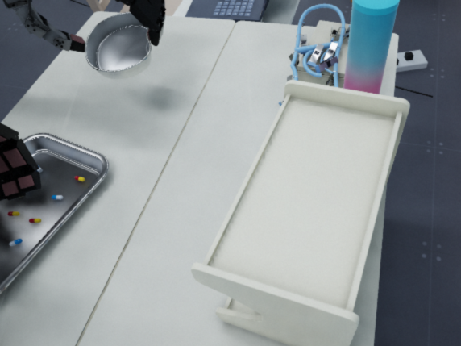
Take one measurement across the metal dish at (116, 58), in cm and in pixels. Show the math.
Physical size ≈ 11.4 cm
Opposite edges: (84, 51), (149, 42)
Apparent size = √((149 − 84)² + (51 − 42)²) = 66 px
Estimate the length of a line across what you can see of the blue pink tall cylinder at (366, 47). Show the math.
Physical size ≈ 6.6 cm
Opposite edges: (348, 45), (388, 51)
Apparent size = √((388 − 348)² + (51 − 45)²) = 40 px
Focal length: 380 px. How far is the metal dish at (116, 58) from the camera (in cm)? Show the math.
Distance = focal length × physical size ÷ apparent size = 380 × 11.4 ÷ 66 = 65.6 cm
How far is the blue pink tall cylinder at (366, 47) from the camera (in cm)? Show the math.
Distance = focal length × physical size ÷ apparent size = 380 × 6.6 ÷ 40 = 62.7 cm
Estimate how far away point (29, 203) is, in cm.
66.8
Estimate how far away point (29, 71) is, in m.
2.085
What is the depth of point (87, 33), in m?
0.962
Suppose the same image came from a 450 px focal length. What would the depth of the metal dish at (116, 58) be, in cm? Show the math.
Distance = focal length × physical size ÷ apparent size = 450 × 11.4 ÷ 66 = 77.7 cm
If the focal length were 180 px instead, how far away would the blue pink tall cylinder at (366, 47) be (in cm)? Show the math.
Distance = focal length × physical size ÷ apparent size = 180 × 6.6 ÷ 40 = 29.7 cm
